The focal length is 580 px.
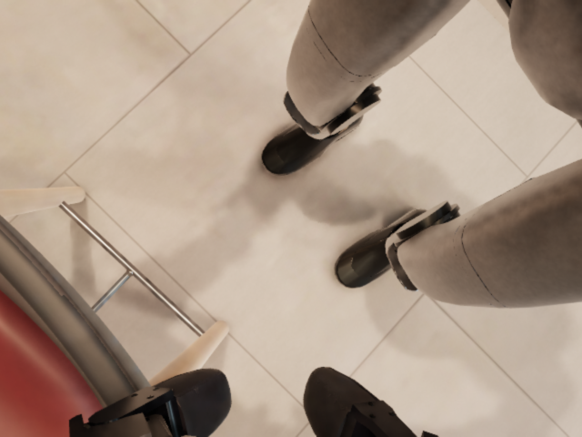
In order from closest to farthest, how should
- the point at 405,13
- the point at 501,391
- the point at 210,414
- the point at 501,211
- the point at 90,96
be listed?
the point at 210,414 → the point at 405,13 → the point at 501,211 → the point at 90,96 → the point at 501,391

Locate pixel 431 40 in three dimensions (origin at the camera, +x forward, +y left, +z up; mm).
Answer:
(1116, -267, 338)

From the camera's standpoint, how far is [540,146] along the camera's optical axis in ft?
3.718

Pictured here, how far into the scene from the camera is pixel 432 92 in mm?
1106

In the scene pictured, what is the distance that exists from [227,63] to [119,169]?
27.1cm

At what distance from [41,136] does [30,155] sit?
3.7 cm

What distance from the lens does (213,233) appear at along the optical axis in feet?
3.323

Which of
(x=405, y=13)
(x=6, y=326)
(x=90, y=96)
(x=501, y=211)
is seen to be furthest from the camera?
(x=90, y=96)

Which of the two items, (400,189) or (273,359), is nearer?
(273,359)

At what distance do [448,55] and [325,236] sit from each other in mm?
425

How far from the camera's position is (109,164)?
0.994m

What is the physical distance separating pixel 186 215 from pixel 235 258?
0.113m

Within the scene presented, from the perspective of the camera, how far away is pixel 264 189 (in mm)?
1035

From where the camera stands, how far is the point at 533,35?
358 mm

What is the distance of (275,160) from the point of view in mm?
1018

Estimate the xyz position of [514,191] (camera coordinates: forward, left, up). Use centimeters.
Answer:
(46.2, -17.5, 2.1)

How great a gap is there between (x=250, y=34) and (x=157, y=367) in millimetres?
609

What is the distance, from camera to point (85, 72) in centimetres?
100.2

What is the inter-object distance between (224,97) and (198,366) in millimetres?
543

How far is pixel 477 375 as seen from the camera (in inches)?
42.09

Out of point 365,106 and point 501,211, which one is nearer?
point 501,211

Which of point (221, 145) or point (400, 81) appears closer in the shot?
point (221, 145)

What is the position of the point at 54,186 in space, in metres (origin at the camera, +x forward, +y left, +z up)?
(0.976, 0.400, 0.055)
